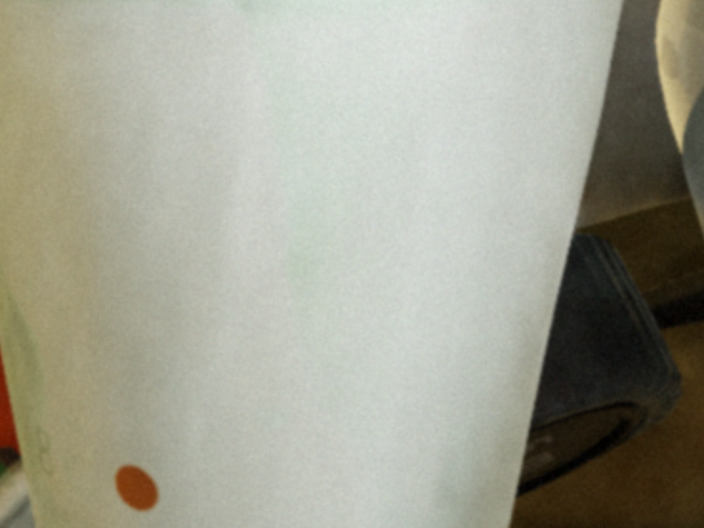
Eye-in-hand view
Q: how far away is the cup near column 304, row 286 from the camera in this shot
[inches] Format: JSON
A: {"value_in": 9.2}
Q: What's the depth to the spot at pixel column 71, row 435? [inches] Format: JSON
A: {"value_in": 9.9}
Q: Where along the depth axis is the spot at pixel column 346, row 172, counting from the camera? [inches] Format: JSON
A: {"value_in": 9.0}
